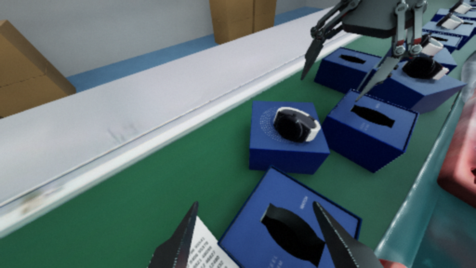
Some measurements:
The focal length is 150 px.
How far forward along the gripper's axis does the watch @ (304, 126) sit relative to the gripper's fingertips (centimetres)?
11.5 centimeters.
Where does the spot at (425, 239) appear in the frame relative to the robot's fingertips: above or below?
Below.
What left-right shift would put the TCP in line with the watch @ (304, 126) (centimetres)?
8.4 centimeters right.
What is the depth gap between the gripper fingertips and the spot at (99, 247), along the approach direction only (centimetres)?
3.6 centimeters.
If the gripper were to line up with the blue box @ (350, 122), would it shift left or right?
Right.
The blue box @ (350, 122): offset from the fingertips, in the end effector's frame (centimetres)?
19.4 centimeters right; 1.2 centimeters down; 17.1 centimeters forward.
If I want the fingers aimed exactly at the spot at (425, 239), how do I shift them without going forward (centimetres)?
26.7 centimeters right; 14.4 centimeters down.
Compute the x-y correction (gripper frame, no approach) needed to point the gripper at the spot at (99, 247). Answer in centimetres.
22.7 centimeters left; 16.2 centimeters down.
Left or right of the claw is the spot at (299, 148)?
Right.
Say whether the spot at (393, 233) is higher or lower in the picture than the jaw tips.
Lower.
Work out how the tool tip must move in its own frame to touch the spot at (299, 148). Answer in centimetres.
8.5 centimeters right; 3.3 centimeters down; 11.6 centimeters forward.
